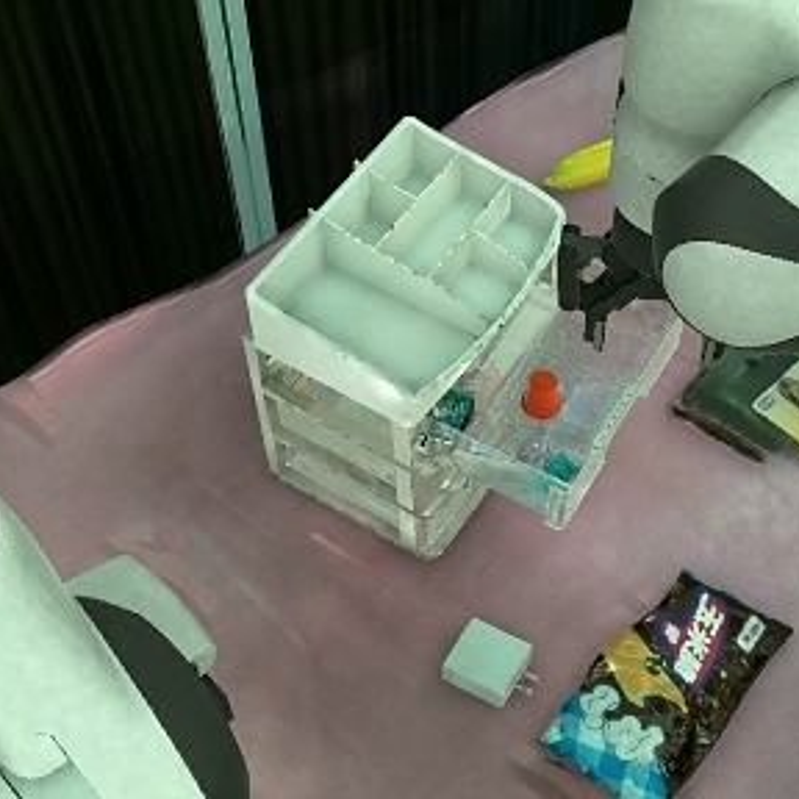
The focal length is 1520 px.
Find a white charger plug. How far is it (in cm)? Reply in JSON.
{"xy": [481, 658], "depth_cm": 114.4}
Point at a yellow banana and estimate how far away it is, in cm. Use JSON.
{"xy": [570, 170], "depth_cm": 143.3}
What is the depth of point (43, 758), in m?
0.485
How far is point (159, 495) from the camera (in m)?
1.255
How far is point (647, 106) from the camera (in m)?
0.776
